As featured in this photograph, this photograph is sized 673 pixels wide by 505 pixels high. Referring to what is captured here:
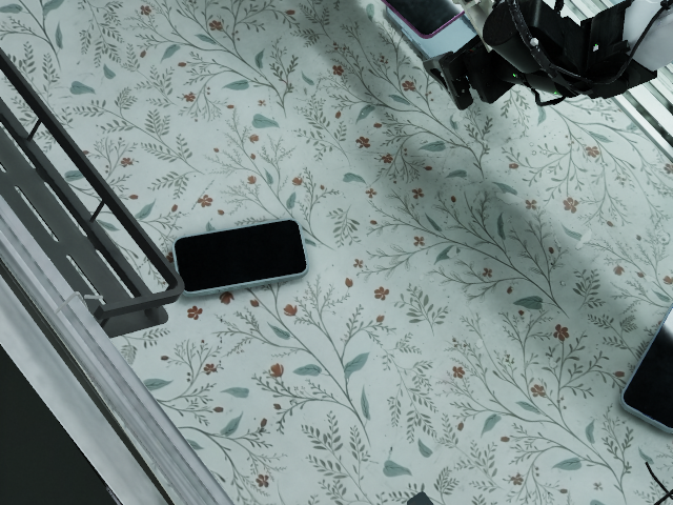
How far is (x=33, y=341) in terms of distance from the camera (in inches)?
74.98

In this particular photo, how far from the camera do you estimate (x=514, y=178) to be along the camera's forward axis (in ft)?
6.508

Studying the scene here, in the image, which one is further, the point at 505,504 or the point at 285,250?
the point at 285,250

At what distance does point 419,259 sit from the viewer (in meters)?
1.937

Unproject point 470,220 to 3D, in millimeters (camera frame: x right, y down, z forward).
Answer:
(156, -37, 1959)

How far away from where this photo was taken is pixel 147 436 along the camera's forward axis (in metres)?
1.395

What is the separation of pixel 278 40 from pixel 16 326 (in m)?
0.477

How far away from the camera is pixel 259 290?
6.298 feet

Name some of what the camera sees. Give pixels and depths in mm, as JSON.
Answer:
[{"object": "black phone", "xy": [238, 251], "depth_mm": 1929}]

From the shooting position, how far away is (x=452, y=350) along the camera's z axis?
188.8 cm

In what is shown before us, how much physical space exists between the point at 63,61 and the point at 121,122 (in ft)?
0.374

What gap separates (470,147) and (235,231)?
0.987 ft

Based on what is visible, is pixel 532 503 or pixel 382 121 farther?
pixel 382 121

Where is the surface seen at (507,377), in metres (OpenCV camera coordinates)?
(0.190, 0.139, 1.874)

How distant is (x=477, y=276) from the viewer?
192.8cm

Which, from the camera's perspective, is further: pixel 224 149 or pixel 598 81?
pixel 224 149

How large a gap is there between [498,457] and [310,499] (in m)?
0.210

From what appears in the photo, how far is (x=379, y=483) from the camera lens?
1821 mm
